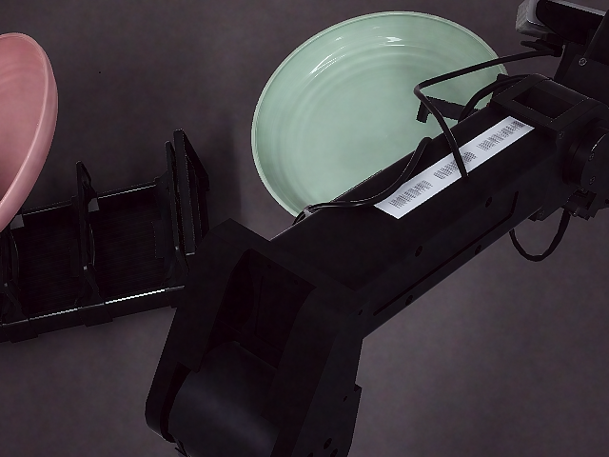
How far away does the surface at (x=434, y=168) sit from the point where this was shot (cm)? Answer in JSON.
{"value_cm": 74.2}
How far does the surface at (x=115, y=7) lie from the point of view of this shot (cm)? Answer in JSON.
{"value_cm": 135.3}
The surface at (x=71, y=66) from the surface at (x=176, y=106), distance (cm)? Answer in JSON.
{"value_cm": 11.8}
closer to camera: the surface at (x=176, y=106) or the surface at (x=331, y=218)? Answer in JSON.
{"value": "surface at (x=331, y=218)"}
Would you say the surface at (x=324, y=197) is behind the surface at (x=71, y=66), depth-wise, from the camera's view? Answer in JSON.
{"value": false}
i need the depth for the surface at (x=174, y=335)
Measure in cm. Answer in JSON.
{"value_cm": 68.4}
Can you measure the surface at (x=434, y=168) to the surface at (x=115, y=7) (cm)? Answer in JSON.
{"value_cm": 68.0}
